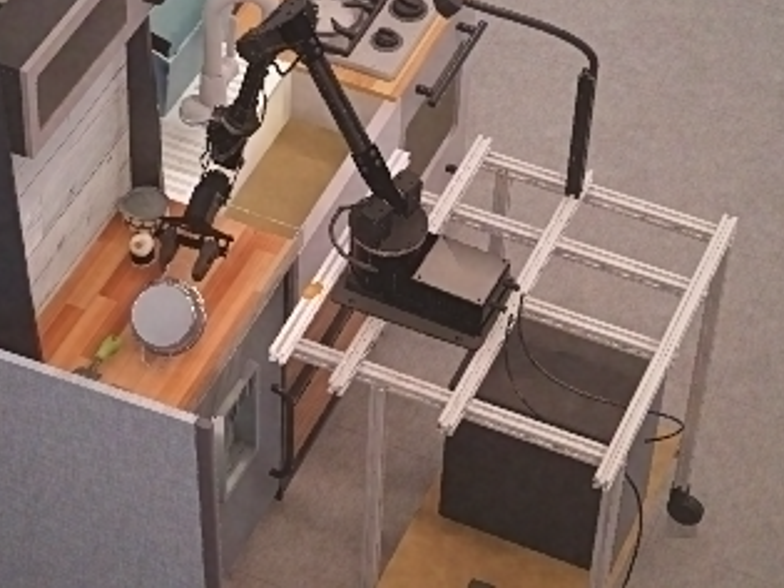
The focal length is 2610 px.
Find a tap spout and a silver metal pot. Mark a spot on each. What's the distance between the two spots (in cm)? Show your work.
Tap spout: at (210, 28), depth ≈ 348.2 cm
Silver metal pot: at (177, 315), depth ≈ 324.1 cm
Gap across the image ≈ 36.4 cm
Depth gap = 348.2 - 324.1 = 24.1 cm
Straight-line distance = √(gap across the image² + depth gap²) = √(36.4² + 24.1²) = 43.7 cm
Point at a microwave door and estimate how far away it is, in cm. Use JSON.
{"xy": [110, 26], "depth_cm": 313.4}
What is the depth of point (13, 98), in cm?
297.4
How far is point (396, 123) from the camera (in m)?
3.679
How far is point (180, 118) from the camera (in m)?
3.577
